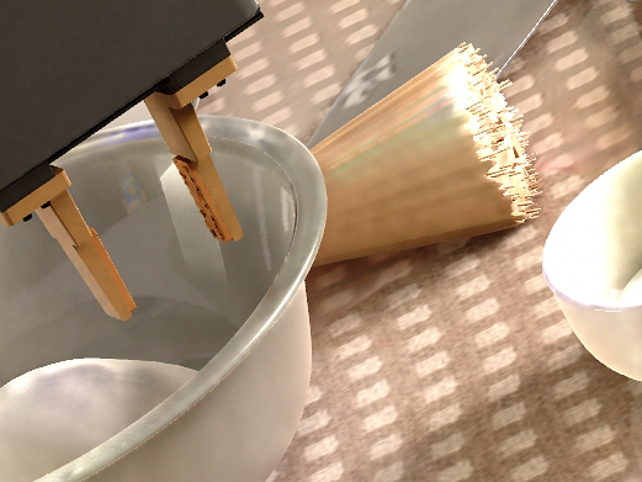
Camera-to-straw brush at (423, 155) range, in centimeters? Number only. 130
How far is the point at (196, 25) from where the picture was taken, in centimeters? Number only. 118
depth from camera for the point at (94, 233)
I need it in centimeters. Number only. 119
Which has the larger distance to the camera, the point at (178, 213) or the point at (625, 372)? point at (178, 213)
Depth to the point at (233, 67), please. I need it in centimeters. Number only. 119
